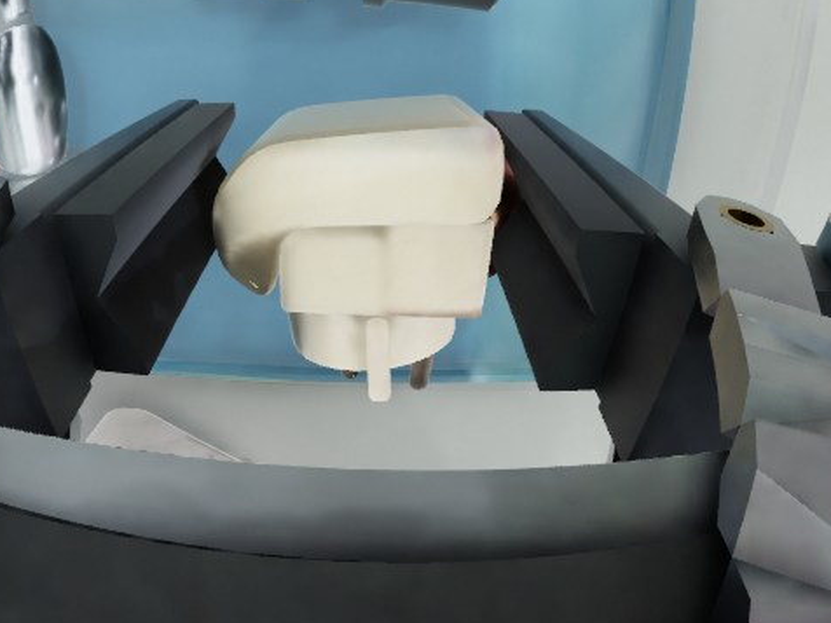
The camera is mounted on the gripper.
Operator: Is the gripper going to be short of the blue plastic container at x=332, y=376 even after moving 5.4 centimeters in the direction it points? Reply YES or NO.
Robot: NO.
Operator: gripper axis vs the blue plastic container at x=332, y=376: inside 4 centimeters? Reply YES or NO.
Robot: NO.
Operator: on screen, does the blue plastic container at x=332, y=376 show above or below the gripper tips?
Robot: Below.
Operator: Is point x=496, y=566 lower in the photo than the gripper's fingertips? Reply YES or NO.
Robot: YES.
